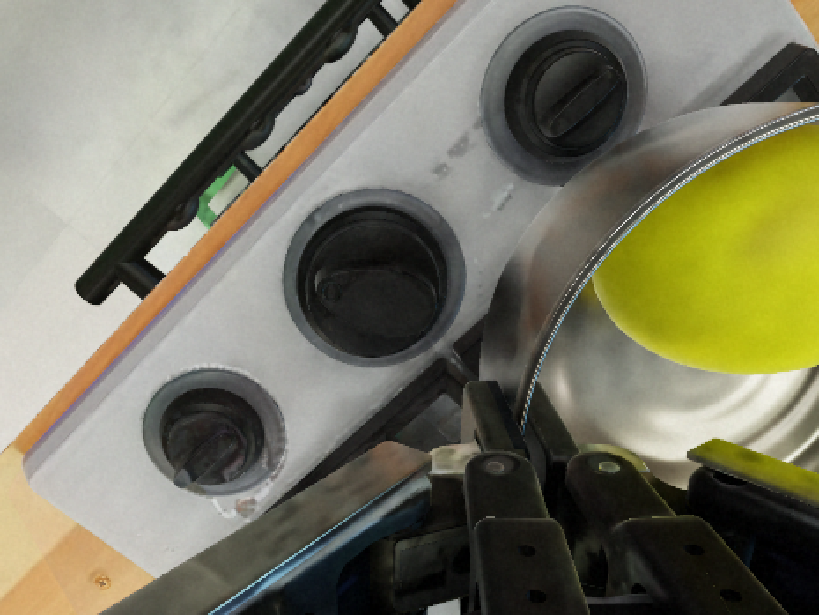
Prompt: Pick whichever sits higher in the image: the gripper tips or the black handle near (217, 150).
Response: the black handle near (217, 150)

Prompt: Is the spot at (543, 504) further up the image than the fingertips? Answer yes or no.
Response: no

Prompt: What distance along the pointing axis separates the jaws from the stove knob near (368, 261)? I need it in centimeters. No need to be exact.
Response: around 7 cm

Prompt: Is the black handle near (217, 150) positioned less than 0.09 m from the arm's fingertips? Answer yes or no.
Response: no

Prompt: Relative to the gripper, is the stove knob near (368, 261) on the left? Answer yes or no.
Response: yes

